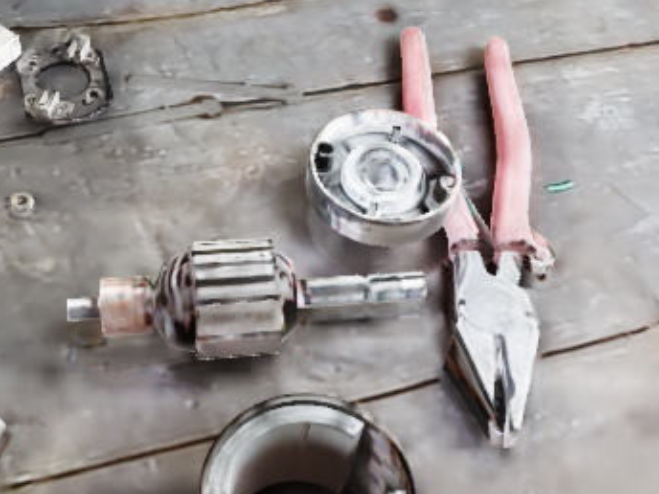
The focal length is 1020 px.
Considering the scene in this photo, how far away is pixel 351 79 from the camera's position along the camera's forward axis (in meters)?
0.451

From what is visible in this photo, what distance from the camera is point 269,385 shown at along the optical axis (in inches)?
13.88

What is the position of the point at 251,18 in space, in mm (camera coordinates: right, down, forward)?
(-36, -105, 468)

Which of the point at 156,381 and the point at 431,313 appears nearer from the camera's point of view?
the point at 156,381

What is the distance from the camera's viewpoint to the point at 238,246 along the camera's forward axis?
0.340m

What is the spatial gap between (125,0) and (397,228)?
187 mm

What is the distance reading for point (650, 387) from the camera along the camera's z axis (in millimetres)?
368

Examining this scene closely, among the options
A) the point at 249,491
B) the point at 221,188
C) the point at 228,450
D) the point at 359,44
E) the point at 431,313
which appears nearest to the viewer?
the point at 228,450

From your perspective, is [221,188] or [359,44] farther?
[359,44]

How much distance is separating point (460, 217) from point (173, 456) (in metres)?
0.139

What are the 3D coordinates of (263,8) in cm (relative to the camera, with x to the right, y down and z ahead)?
(-3.1, -11.1, 47.3)

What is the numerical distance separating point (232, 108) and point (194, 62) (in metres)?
0.032

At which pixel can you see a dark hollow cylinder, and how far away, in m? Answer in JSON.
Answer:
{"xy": [322, 443], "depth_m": 0.305}

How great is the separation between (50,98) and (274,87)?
9.3cm

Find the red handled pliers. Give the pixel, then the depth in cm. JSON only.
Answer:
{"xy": [497, 299], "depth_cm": 36.8}

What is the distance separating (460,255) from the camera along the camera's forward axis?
382 mm

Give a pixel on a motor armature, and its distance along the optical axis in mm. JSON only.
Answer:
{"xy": [261, 303], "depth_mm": 330}

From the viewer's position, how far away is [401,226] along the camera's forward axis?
1.192 ft

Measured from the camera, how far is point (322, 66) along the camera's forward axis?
0.454 m

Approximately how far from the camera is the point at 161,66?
44.3 cm

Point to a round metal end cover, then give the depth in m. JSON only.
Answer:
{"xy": [403, 186], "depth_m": 0.382}
